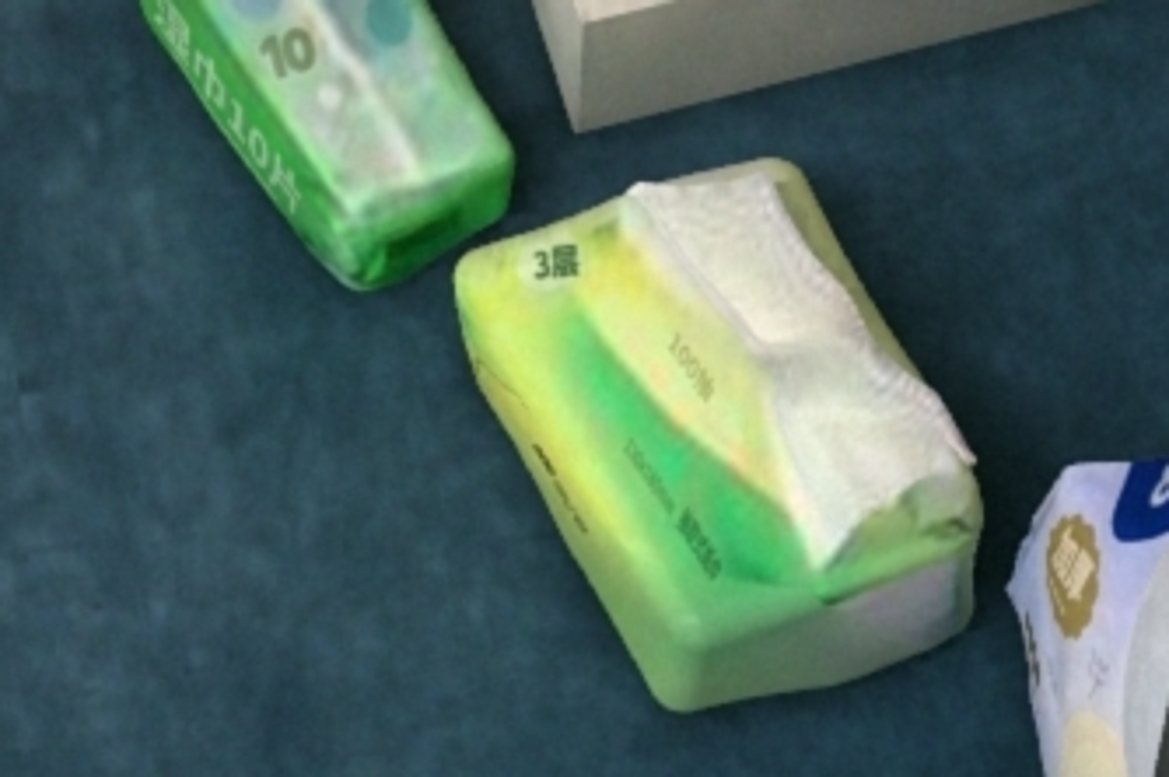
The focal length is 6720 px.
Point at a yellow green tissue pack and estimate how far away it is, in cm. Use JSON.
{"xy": [838, 502], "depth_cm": 180.1}
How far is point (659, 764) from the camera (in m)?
1.836
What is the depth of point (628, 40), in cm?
187.6
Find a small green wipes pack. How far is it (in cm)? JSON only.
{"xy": [369, 204], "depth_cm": 186.9}
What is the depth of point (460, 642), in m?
1.851
